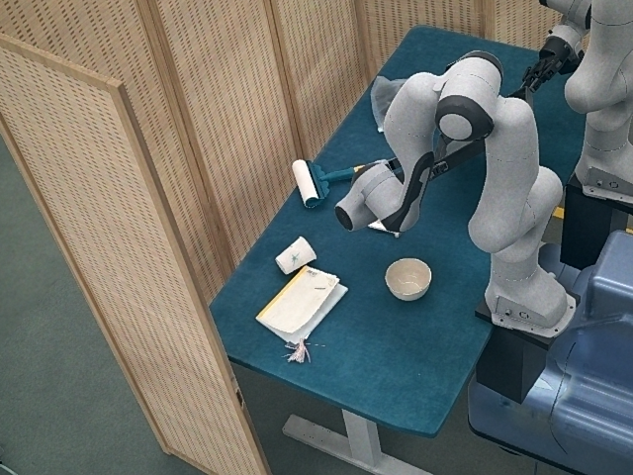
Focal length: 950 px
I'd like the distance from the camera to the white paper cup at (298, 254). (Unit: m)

2.55 m

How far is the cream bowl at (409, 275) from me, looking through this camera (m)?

2.50 m

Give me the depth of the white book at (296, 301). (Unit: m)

2.51 m

